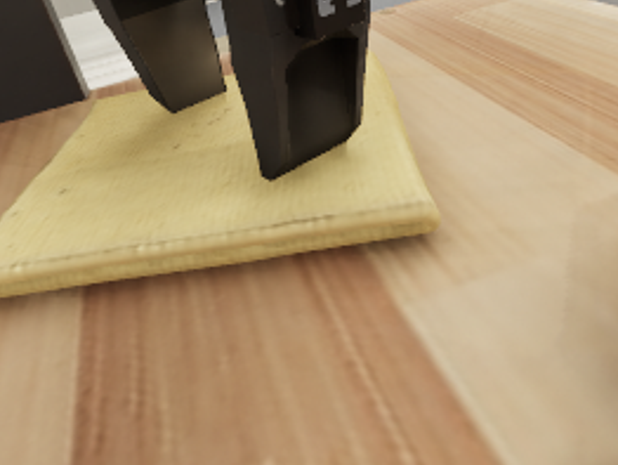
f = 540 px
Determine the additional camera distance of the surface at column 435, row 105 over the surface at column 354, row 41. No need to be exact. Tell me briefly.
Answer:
Looks like 2 inches.
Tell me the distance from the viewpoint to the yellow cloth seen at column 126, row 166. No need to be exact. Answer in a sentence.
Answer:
The camera is 6 inches from the yellow cloth seen at column 126, row 166.
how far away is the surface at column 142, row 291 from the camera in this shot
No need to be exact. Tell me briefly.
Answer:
5 inches, roughly.
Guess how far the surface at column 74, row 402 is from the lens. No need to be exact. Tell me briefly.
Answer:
Around 4 inches.
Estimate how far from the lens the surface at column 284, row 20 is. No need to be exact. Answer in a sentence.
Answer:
I'd say 4 inches.
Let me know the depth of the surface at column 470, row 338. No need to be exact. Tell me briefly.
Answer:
4 inches from the camera.
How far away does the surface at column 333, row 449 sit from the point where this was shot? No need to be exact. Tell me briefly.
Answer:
About 3 inches.
